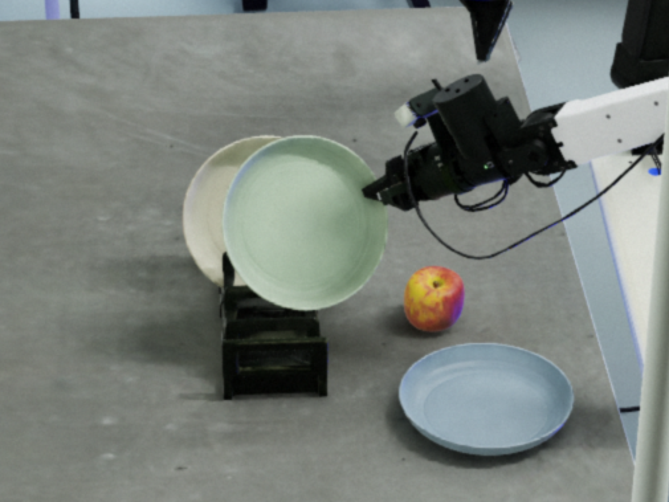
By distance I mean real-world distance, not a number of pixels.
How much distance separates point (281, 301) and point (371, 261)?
116mm

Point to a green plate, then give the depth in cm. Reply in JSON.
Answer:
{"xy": [321, 241], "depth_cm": 277.1}

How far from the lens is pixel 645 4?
3055mm

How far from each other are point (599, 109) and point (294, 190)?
396 millimetres

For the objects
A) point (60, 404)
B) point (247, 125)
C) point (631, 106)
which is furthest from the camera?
point (247, 125)

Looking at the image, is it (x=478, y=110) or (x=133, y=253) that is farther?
(x=133, y=253)

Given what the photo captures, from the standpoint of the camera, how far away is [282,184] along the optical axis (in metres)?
2.759

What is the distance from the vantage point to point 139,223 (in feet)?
10.014

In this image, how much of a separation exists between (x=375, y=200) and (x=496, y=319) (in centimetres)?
22.3

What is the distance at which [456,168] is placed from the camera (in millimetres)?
2671

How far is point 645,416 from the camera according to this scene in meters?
1.380

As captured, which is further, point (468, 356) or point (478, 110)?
point (468, 356)

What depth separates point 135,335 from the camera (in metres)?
2.851

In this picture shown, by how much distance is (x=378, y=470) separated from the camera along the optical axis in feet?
8.662

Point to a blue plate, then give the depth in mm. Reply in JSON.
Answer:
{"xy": [455, 416], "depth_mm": 2713}

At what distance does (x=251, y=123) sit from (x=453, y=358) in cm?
60.6

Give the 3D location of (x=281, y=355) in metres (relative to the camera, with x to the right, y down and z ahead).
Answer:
(-0.061, 0.120, 2.800)

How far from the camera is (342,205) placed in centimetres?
277.9

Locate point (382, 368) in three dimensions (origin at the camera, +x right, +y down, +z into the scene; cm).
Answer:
(5.5, 13.5, 279.6)
